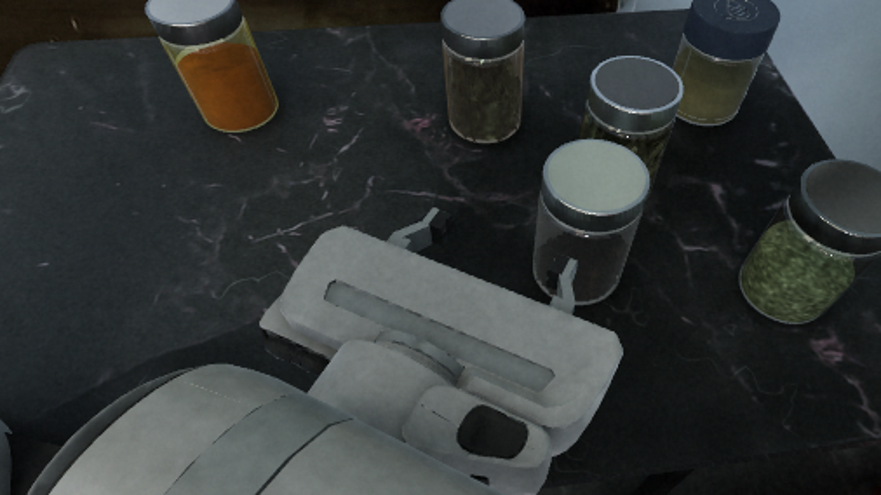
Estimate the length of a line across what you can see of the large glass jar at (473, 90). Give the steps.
Physical span ≈ 7.7 cm
Opposite edges: (446, 90), (522, 90)
Span in the image = 522 - 446 = 76 px
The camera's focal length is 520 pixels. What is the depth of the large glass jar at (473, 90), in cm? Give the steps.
Depth = focal length · physical span / span in the image = 520 · 7.7 / 76 = 52.7 cm
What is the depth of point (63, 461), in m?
0.133
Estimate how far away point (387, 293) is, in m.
0.305
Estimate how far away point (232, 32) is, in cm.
48.9
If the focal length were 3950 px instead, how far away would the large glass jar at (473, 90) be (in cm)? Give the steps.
Depth = focal length · physical span / span in the image = 3950 · 7.7 / 76 = 400.2 cm
